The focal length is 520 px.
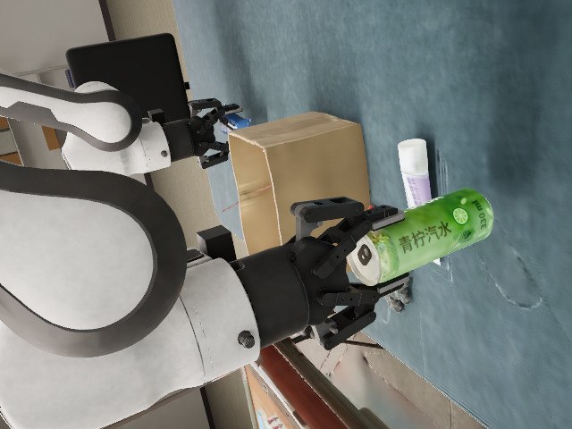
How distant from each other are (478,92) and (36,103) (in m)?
0.625

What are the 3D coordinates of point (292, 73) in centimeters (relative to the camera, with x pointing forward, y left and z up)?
(88.0, -1.1, 23.9)

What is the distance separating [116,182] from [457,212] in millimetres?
332

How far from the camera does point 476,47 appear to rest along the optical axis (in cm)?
52.1

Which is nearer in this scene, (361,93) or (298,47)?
(361,93)

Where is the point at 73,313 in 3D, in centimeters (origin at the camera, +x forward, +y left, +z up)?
(25.2, 10.3, -4.8)

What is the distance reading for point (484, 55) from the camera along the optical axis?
0.515 m

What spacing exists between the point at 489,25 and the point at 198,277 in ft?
1.200

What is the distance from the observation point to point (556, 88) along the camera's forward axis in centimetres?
45.7

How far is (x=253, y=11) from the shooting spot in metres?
0.944

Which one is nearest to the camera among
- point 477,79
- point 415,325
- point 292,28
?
point 477,79

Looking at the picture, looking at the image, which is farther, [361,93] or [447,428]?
[447,428]

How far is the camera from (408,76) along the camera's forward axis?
2.044 ft

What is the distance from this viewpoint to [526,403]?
60.7 cm

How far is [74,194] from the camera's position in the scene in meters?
0.258

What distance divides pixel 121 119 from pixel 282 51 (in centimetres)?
29.5

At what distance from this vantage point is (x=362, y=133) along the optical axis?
74.7 cm
